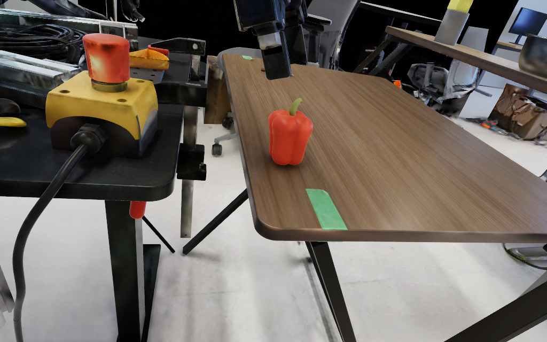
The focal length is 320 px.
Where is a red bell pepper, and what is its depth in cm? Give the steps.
Pixel: (291, 130)
Edge pixels: (289, 108), (292, 164)
Size in the image = √((292 - 289)² + (164 - 108)²) = 56 px
Physical size ≈ 6.2 cm
Depth = focal length × physical size / size in the image = 320 × 6.2 / 56 = 35.4 cm
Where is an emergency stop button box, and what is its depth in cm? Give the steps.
Pixel: (123, 110)
Edge pixels: (99, 154), (105, 33)
Size in the image = √((105 - 99)² + (154 - 33)²) = 121 px
Physical size ≈ 11.0 cm
Depth = focal length × physical size / size in the image = 320 × 11.0 / 121 = 29.1 cm
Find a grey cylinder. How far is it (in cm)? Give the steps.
Pixel: (446, 35)
Edge pixels: (441, 22), (461, 31)
Size in the image = √((461 - 441)² + (31 - 22)²) = 22 px
Physical size ≈ 4.3 cm
Depth = focal length × physical size / size in the image = 320 × 4.3 / 22 = 62.5 cm
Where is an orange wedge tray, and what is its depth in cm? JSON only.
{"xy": [138, 61], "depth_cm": 51.2}
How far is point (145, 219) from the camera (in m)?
1.051
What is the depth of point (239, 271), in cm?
111.9
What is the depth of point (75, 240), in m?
1.097
